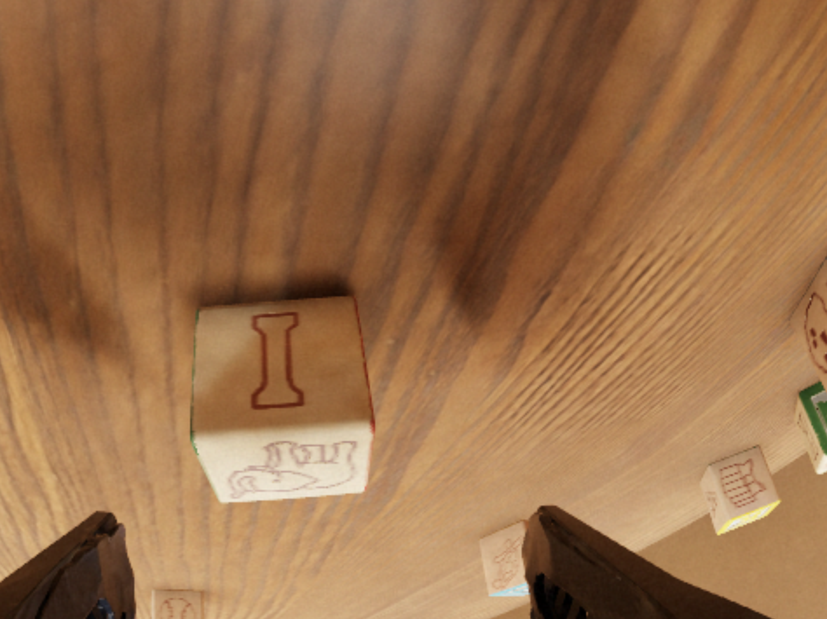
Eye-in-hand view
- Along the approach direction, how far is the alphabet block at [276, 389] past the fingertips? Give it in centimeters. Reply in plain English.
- The approach depth from the fingertips to the alphabet block at [276, 389] is about 1.3 centimeters.
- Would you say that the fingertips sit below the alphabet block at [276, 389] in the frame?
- Yes.
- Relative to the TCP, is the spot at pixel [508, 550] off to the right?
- yes
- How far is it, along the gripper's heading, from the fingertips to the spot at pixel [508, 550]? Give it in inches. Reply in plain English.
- The approach depth from the fingertips to the spot at pixel [508, 550] is about 4.4 inches.
